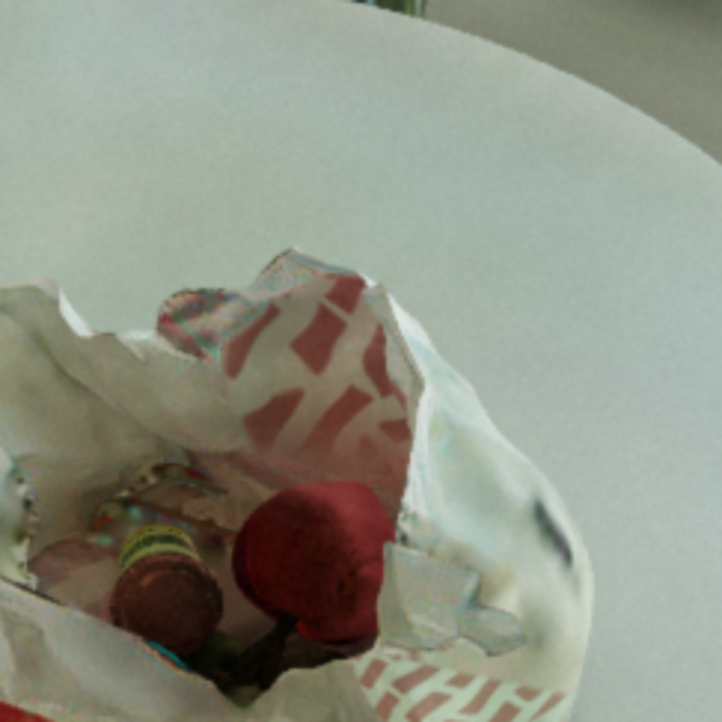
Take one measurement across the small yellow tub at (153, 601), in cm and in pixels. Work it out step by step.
Actual size ~ 5.6 cm
Edge pixels: (119, 563), (222, 615)
Size in pixels = sqrt((222 - 119)**2 + (615 - 563)**2) = 115 px
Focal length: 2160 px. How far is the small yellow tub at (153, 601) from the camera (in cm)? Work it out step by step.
Distance from the camera = focal length * actual size / size in pixels = 2160 * 5.6 / 115 = 105.2 cm
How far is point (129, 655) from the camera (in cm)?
94.7
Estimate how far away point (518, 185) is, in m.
1.303
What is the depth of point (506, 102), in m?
1.373
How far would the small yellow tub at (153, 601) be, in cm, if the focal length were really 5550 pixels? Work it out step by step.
Distance from the camera = focal length * actual size / size in pixels = 5550 * 5.6 / 115 = 270.3 cm
